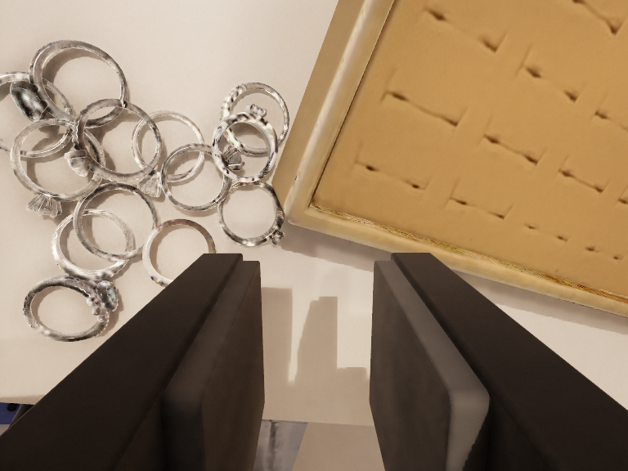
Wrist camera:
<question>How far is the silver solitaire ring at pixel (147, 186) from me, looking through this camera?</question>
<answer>About 10.7 centimeters</answer>
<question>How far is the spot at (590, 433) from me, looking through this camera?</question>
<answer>About 2.4 centimeters</answer>
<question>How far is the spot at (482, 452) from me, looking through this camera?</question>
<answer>About 3.0 centimeters</answer>
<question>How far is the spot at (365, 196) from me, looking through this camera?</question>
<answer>About 10.9 centimeters</answer>
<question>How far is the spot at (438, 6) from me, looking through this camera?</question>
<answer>About 9.2 centimeters</answer>
